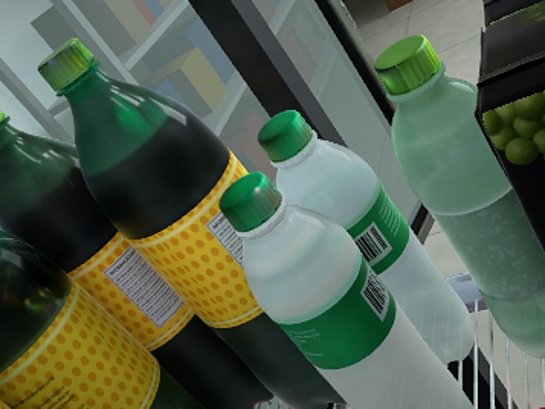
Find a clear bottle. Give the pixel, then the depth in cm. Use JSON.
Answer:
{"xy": [396, 400], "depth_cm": 35.6}

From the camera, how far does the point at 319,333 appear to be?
32.9 centimetres

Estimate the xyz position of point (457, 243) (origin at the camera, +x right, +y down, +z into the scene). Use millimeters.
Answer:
(106, 22, 357)

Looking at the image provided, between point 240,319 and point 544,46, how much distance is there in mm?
270

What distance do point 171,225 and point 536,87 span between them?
0.239 m

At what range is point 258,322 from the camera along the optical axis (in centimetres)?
40.7

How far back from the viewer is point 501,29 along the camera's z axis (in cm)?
22.4

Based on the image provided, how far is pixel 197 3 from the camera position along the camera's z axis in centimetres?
64.4

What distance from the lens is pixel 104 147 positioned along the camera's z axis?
350 millimetres

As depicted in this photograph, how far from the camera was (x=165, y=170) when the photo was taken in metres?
0.353

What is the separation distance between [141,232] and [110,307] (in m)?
0.087

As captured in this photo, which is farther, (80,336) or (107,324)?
(107,324)

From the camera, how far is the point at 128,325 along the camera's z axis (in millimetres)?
438

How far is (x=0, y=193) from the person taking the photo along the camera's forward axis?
15.63 inches

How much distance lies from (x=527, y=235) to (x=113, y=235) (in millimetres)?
258

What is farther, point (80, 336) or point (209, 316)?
point (209, 316)

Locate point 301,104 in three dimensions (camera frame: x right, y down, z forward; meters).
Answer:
(0.032, -0.114, 0.695)
